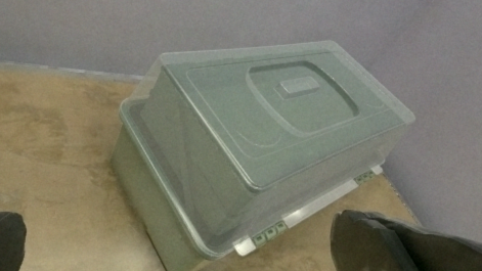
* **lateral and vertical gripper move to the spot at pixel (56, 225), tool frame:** 16.2 cm to the left, 31.2 cm down
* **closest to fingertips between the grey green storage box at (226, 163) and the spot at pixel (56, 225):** The grey green storage box at (226, 163)
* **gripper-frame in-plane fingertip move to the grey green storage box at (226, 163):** 3.5 cm to the right, 17.9 cm down
